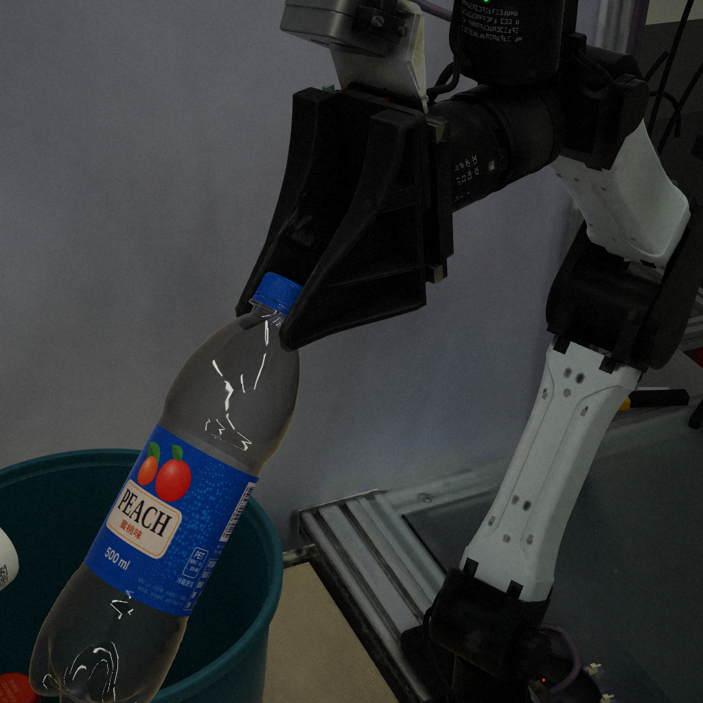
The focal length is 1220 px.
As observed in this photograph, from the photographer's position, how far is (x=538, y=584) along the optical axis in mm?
922

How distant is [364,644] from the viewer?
1110mm

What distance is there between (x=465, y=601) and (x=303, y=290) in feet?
1.368

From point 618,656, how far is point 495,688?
167 millimetres

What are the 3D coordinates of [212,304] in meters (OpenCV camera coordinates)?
(-0.122, -0.041, 1.071)

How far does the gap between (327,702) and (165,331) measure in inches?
13.62

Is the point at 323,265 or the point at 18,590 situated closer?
the point at 323,265

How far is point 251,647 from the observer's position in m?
0.725

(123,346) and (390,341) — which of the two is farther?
(390,341)

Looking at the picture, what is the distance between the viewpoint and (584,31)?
1095mm

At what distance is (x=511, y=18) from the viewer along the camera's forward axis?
2.029 feet

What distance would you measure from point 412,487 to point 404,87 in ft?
2.396

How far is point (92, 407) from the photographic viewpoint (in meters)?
1.071

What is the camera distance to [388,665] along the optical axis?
1090mm

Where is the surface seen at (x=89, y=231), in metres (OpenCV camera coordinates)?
(-0.211, -0.097, 0.984)

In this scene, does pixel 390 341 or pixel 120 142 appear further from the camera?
pixel 390 341

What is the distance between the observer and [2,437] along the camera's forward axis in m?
1.047

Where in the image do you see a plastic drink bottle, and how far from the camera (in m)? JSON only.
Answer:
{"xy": [252, 404], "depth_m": 0.579}
